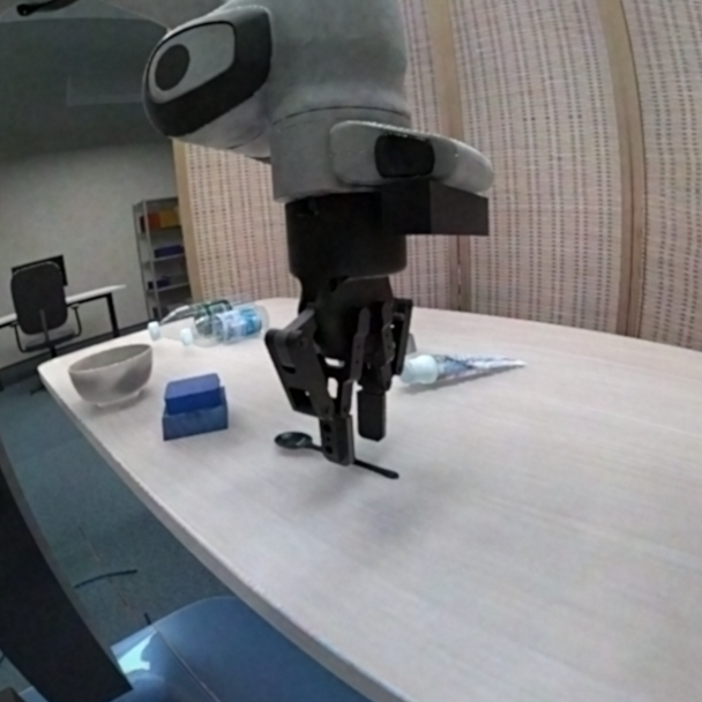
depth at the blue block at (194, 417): 14.8 in
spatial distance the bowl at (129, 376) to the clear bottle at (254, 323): 12.5 in
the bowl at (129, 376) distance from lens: 18.1 in
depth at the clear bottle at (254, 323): 29.7 in
